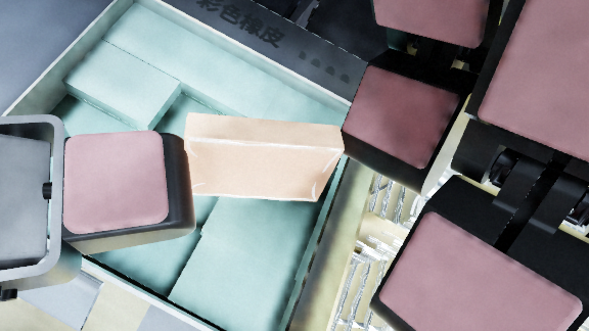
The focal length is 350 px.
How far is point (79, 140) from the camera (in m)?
0.08
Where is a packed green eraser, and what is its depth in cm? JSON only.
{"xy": [237, 221], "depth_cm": 14.0}
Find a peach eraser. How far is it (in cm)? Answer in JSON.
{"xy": [280, 148], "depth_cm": 9.0}
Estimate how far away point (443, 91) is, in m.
0.08
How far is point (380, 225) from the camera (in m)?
0.13
